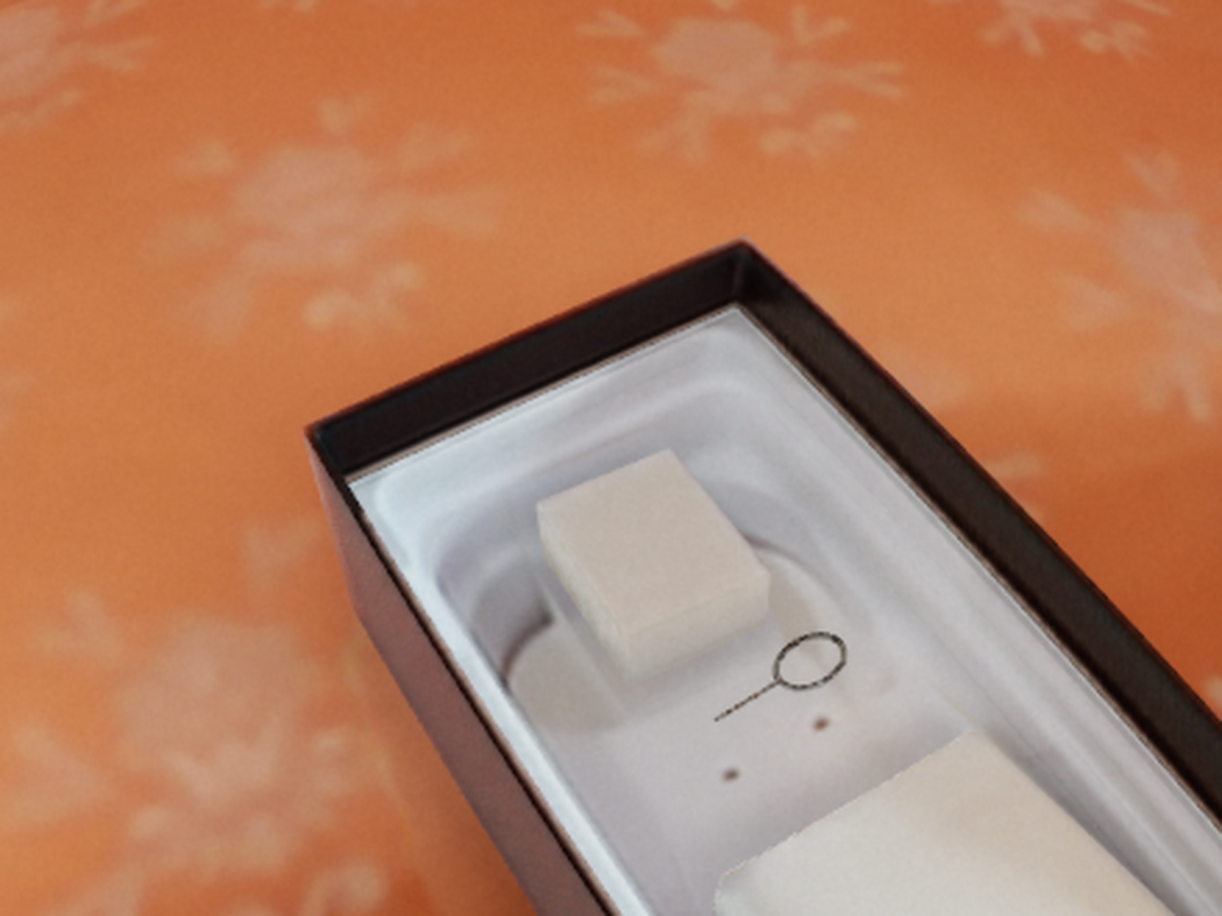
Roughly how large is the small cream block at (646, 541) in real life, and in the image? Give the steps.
Physical size ≈ 3.7 cm
Opposite edges: (614, 470), (698, 655)
Size in the image = √((698 - 614)² + (655 - 470)²) = 203 px
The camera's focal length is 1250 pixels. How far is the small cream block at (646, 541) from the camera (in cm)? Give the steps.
Depth = focal length × physical size / size in the image = 1250 × 3.7 / 203 = 22.8 cm
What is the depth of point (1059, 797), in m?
0.198
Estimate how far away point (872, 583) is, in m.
0.228
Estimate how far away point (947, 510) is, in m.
0.216
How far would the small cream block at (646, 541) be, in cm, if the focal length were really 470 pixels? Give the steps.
Depth = focal length × physical size / size in the image = 470 × 3.7 / 203 = 8.6 cm
